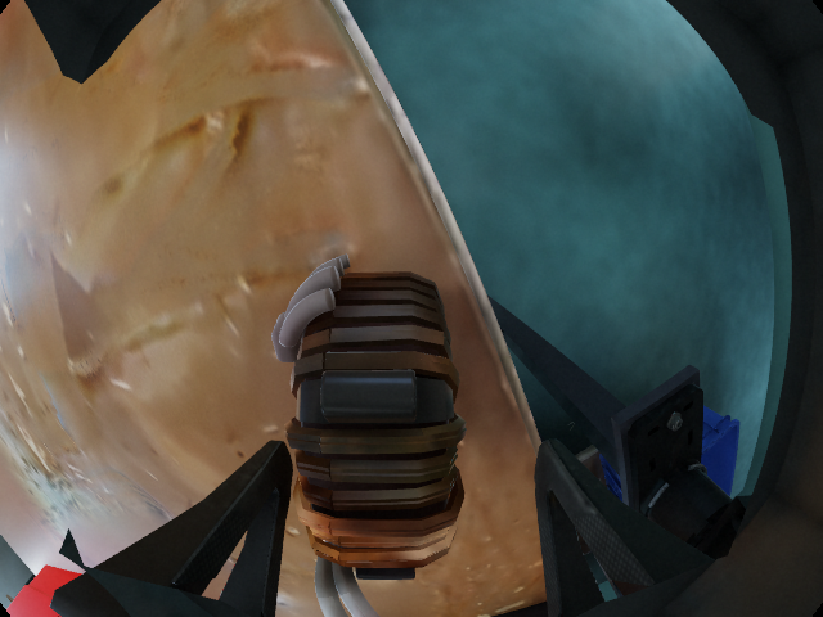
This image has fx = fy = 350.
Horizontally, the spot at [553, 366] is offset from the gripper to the right.
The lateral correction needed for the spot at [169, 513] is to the left.
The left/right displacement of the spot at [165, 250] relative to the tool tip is fifteen centimetres to the left.
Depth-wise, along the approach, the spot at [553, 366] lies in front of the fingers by twenty-nine centimetres.
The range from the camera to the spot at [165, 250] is seventeen centimetres.
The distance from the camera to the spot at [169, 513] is twenty-two centimetres.
